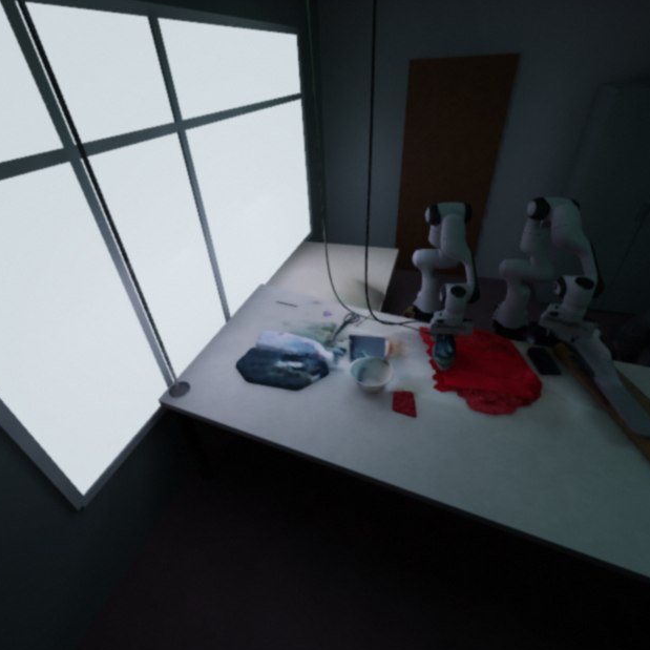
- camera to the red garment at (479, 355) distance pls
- Roughly 184 centimetres
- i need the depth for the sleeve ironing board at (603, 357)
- Roughly 165 centimetres
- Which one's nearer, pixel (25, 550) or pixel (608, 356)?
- Pixel (25, 550)
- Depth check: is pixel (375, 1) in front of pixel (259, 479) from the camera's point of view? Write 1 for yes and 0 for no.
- 1
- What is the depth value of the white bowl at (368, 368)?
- Roughly 174 centimetres
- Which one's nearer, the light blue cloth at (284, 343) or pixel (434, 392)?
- Pixel (434, 392)
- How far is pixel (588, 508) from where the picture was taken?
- Roughly 124 centimetres
